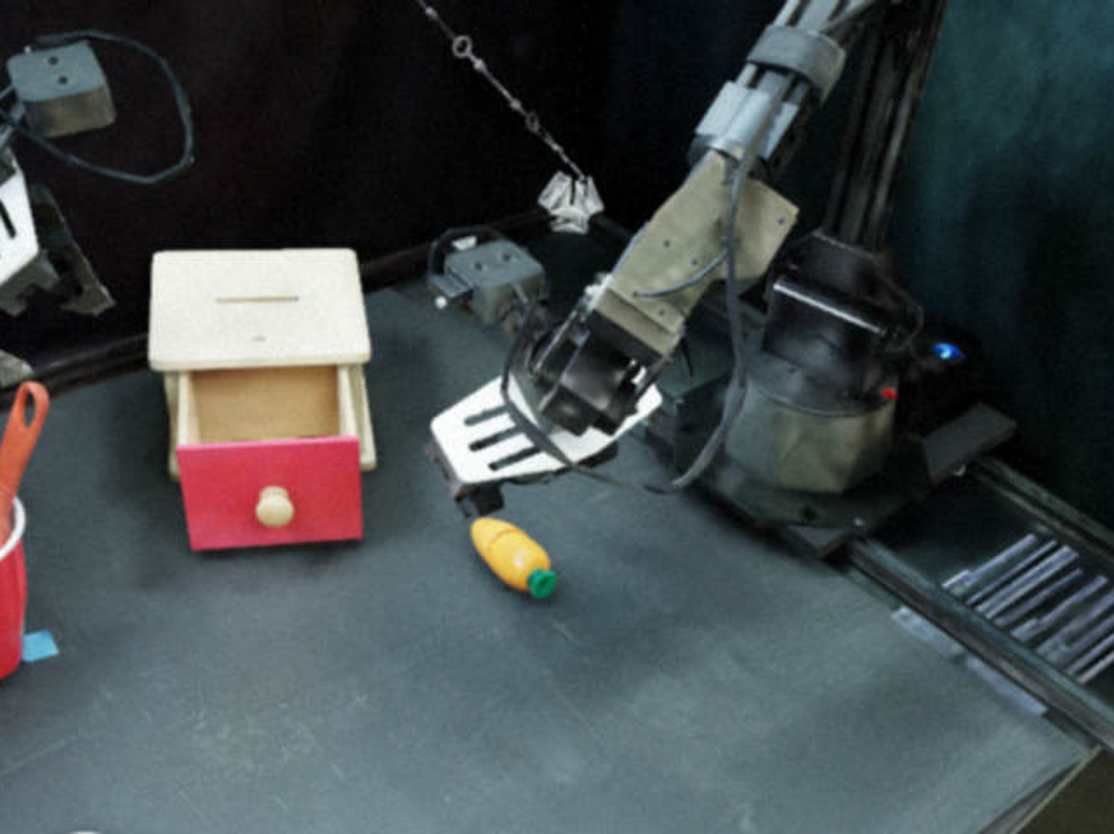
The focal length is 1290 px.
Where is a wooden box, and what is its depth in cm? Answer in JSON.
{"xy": [232, 315], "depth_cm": 93.8}
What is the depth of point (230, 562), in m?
0.91
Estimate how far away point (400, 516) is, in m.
0.96
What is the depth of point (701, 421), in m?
1.04
